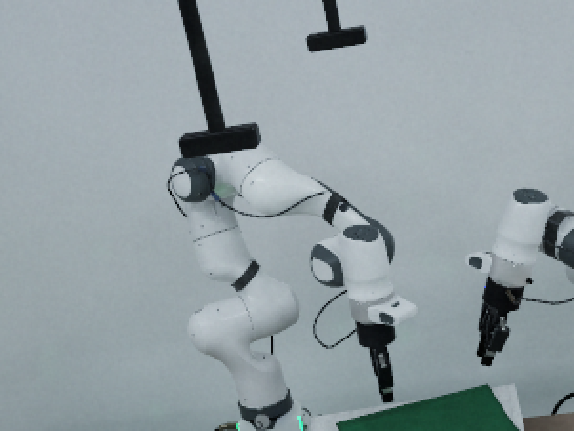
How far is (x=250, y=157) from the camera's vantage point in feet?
9.03

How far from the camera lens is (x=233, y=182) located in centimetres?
277.7

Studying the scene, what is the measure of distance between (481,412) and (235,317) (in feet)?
1.97

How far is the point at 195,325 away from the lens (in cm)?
287.8

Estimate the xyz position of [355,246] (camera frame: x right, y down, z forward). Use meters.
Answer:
(0.131, 0.060, 2.533)

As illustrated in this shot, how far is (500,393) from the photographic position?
2640 mm

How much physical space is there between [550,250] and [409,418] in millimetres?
430

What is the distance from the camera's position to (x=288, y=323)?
2929mm

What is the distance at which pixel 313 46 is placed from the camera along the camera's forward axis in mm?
2233

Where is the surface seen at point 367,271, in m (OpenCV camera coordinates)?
(0.153, 0.107, 2.540)

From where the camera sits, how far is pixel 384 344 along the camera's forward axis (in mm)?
2593

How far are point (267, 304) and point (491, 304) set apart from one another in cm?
54.0

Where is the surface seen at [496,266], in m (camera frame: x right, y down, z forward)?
(0.404, 0.097, 2.561)

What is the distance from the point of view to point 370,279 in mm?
2545

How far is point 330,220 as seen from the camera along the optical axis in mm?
2747
